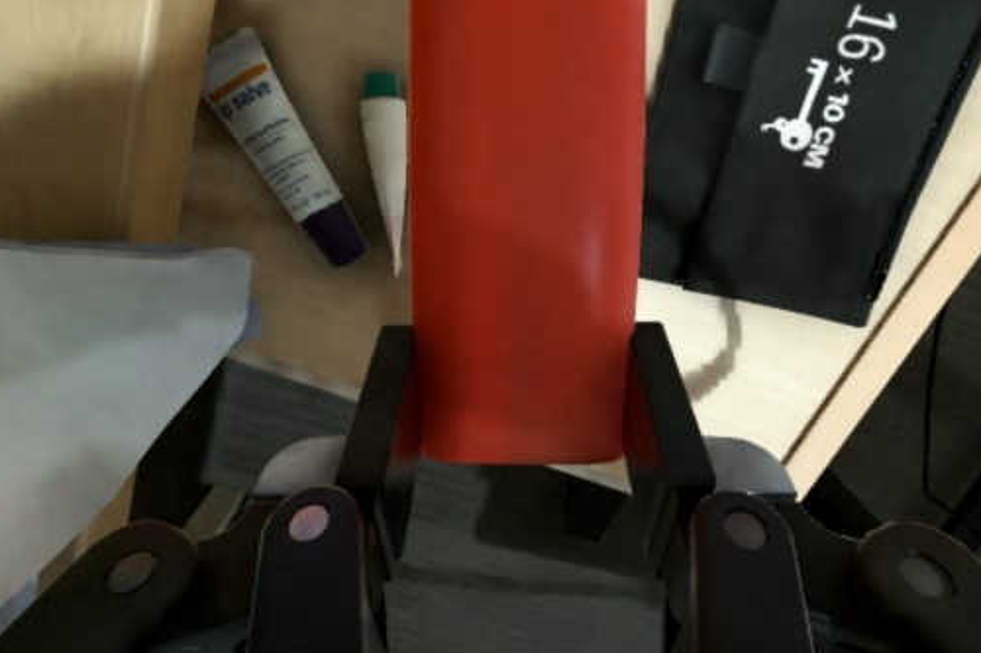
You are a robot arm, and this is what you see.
Question: 4 centimeters wide hole, the small tube near (240, 91) pass or not
Answer in JSON.
Answer: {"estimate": true}

Question: how long is the small tube near (240, 91) actually, not in the image
(Unit: centimeters) Answer in JSON.
Answer: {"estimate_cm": 6.3}

Question: In three-dimensional space, how far apart are the small tube near (240, 91) and the black pouch near (866, 59)? (Unit: centimeters) Answer in JSON.
Answer: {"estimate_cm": 21.1}

Question: Need depth of the small tube near (240, 91) from the camera. (Unit: centimeters) Answer in JSON.
Answer: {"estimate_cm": 17.4}

